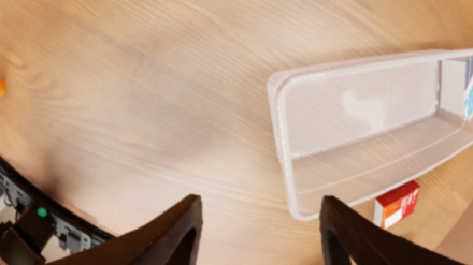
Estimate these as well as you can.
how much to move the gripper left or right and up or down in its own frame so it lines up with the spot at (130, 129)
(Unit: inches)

6.0 left / 1.1 down

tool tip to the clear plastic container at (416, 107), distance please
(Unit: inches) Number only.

12.5

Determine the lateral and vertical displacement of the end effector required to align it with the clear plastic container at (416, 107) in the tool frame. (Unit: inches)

9.6 right / 0.6 down

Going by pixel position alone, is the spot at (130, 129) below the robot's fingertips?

no

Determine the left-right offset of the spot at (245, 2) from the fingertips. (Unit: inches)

0.6 left

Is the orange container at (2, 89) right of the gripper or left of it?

left

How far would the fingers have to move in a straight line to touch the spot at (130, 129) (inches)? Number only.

8.2

